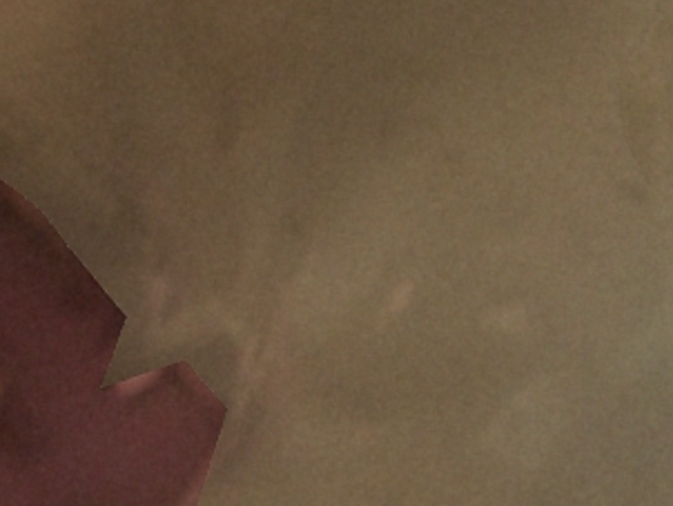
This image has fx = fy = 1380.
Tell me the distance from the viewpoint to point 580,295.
Roughly 0.482 meters.
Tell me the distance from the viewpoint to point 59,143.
Roughly 0.434 meters.
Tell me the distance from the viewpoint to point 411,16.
Roughly 0.497 meters.
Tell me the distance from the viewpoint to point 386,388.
Roughly 0.450 meters.
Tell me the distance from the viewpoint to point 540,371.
Roughly 0.469 meters.
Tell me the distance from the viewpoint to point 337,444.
Roughly 0.437 meters.
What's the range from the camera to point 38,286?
Roughly 0.383 meters.
